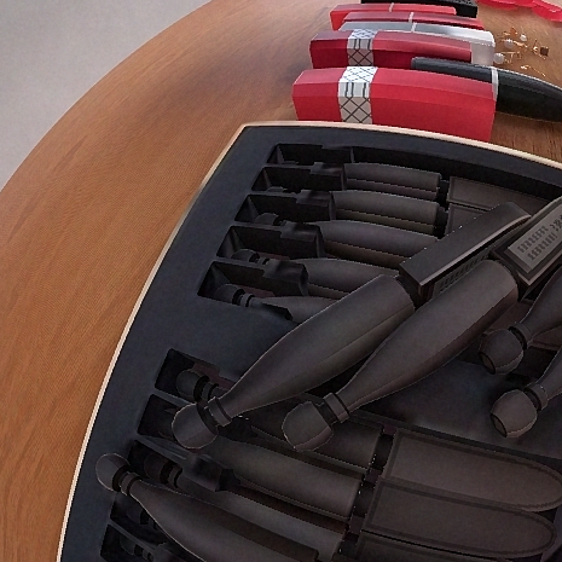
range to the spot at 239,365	6.9 cm
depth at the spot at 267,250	9.6 cm
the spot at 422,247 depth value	7.5 cm
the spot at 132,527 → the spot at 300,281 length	7.2 cm
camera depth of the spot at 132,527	6.0 cm
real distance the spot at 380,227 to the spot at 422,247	1.2 cm
